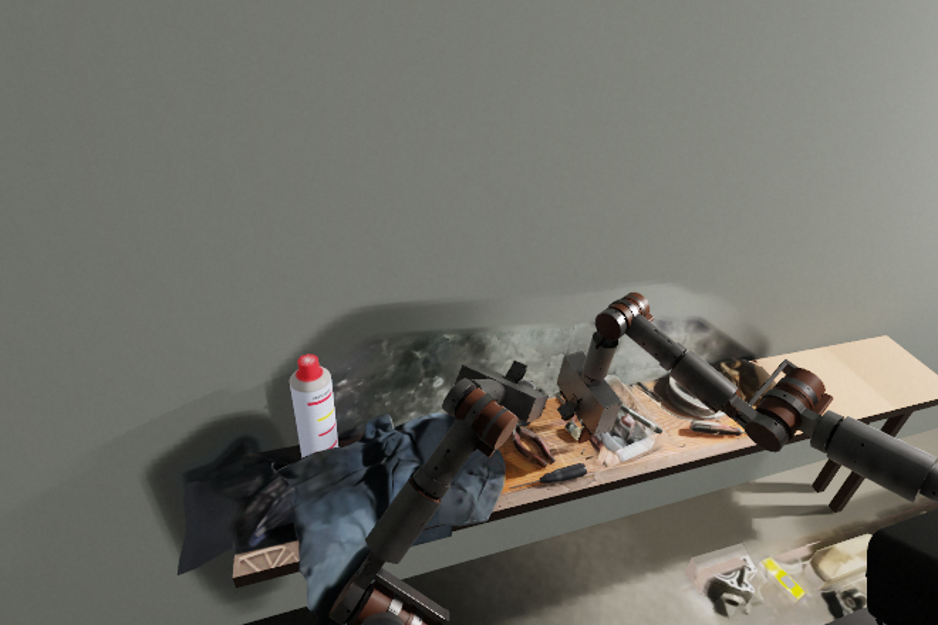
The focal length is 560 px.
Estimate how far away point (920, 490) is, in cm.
78.8
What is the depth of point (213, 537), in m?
0.94
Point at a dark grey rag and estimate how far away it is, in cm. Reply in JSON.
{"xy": [238, 502], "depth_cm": 96.4}
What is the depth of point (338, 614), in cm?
74.4
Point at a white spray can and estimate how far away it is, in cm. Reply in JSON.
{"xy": [319, 433], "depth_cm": 100.5}
